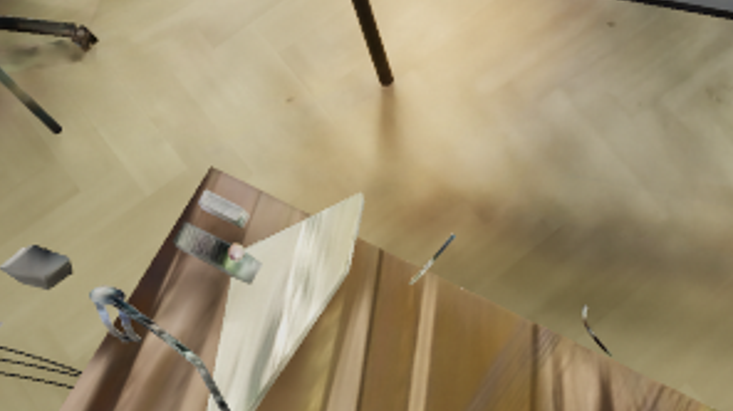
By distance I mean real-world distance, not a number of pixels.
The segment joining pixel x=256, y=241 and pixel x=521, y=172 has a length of 3 feet.
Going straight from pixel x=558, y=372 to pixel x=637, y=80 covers 4 feet.
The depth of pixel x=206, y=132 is 10 feet.
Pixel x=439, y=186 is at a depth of 10 feet.
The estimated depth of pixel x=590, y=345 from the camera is 9 feet.
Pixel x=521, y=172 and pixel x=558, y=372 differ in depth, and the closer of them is pixel x=558, y=372.
